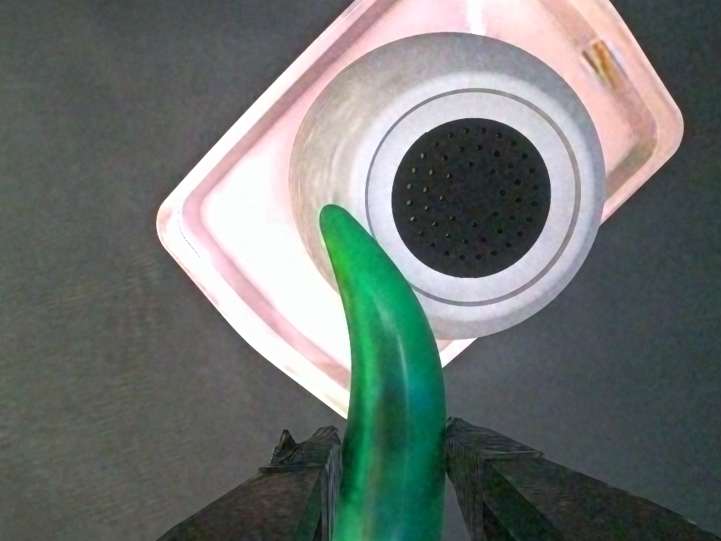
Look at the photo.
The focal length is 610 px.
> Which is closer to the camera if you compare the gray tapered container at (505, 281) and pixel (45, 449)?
gray tapered container at (505, 281)
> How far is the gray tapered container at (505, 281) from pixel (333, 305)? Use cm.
12.8
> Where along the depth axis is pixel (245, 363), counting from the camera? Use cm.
30.6
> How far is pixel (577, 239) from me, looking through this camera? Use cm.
18.4
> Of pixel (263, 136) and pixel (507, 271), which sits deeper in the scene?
pixel (263, 136)
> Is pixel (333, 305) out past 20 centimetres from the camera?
Yes
